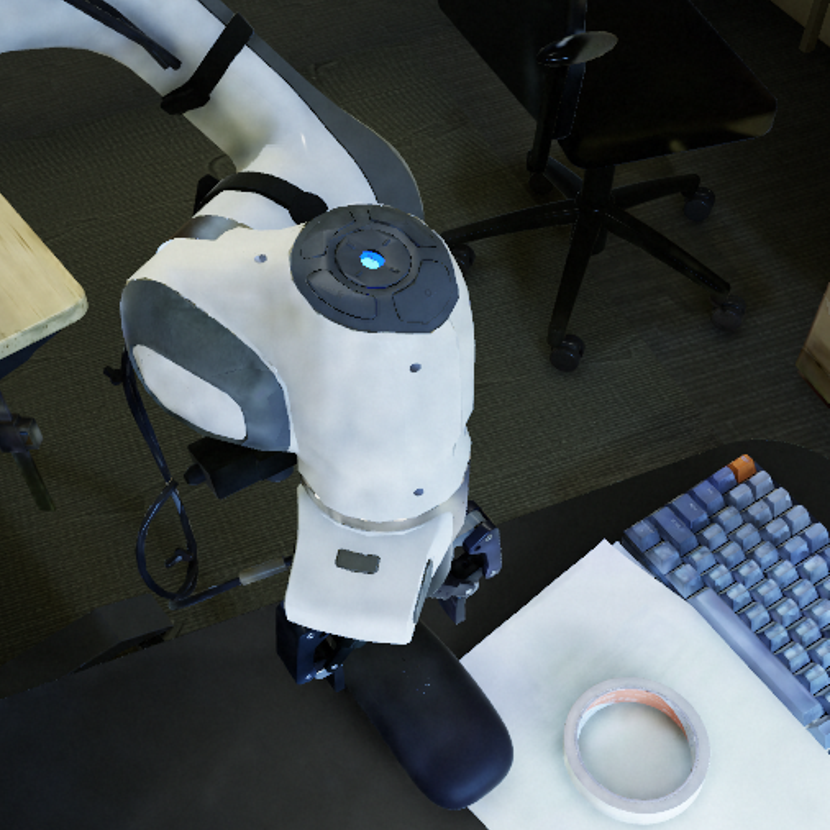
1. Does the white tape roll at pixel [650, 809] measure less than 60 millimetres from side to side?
No
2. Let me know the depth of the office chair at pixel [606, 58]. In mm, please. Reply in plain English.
The z-distance from the camera to the office chair at pixel [606, 58] is 1735 millimetres.
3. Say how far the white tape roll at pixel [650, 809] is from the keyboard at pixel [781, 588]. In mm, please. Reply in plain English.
The estimated distance from the keyboard at pixel [781, 588] to the white tape roll at pixel [650, 809] is 202 millimetres.
